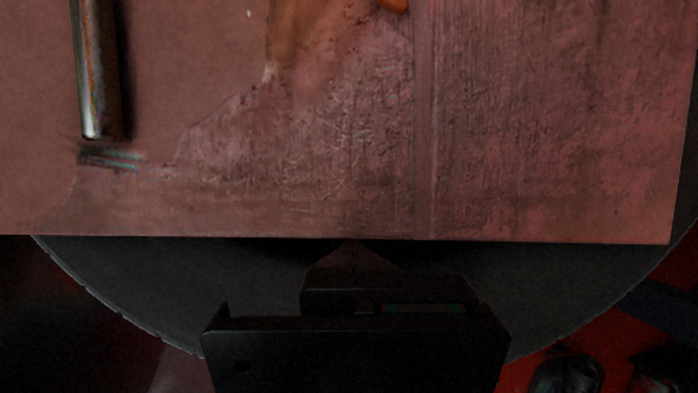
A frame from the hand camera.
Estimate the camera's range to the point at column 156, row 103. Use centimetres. About 15.4 centimetres.
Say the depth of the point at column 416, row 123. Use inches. About 6.2 inches.
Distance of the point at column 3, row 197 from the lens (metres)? About 0.158 metres.
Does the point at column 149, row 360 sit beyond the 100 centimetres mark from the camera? No.
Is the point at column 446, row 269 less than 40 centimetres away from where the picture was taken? Yes.
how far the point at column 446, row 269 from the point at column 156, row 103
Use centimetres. About 22.5 centimetres.
